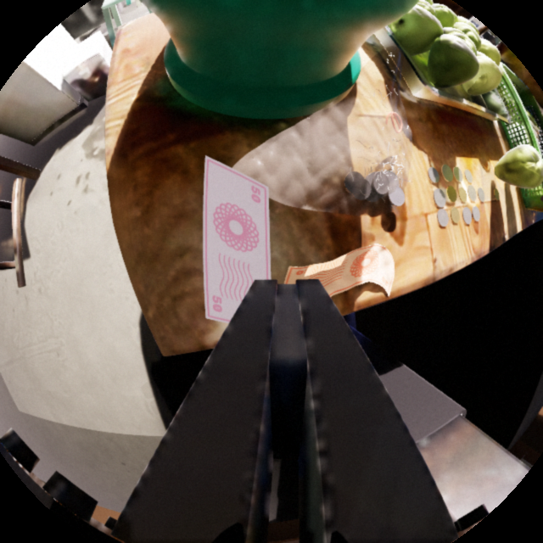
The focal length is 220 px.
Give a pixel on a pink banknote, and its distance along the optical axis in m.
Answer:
[247, 221], 0.216 m

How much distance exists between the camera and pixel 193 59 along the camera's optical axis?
140mm

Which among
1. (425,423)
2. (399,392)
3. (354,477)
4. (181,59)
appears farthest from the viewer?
(399,392)

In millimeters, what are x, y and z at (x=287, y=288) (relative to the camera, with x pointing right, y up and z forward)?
(4, -4, 58)

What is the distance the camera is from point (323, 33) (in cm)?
9.3

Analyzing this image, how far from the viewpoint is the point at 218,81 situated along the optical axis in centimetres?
16.8

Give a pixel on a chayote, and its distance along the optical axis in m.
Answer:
(436,80), 0.183 m

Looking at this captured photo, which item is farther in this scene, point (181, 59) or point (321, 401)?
point (181, 59)

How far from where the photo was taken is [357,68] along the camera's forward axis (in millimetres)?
185

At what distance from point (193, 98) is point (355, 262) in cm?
25.5

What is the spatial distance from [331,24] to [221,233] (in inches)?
8.15

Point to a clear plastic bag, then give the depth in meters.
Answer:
(357, 178), 0.203 meters

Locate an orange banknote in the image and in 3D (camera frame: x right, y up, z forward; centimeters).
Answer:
[346,266], at (7.7, 0.5, 22.2)

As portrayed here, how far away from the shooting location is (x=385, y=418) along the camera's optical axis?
1.6cm

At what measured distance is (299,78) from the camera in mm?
161

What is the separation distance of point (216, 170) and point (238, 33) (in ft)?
0.44

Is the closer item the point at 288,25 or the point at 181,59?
the point at 288,25

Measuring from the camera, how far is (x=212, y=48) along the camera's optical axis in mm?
116

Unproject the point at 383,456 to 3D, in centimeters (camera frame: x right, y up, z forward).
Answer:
(0.9, -1.5, 1.2)

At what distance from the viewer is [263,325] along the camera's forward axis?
36mm

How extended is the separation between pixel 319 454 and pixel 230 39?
0.21 m
